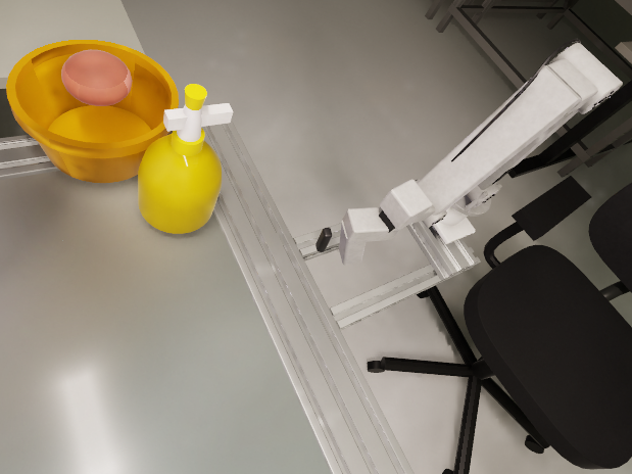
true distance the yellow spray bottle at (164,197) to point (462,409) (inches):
51.9
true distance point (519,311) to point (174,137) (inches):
37.8
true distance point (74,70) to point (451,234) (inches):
20.8
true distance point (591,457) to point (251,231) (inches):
35.4
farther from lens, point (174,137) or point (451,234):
point (451,234)
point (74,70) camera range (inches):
16.9
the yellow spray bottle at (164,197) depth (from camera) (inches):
17.9
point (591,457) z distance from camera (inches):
37.1
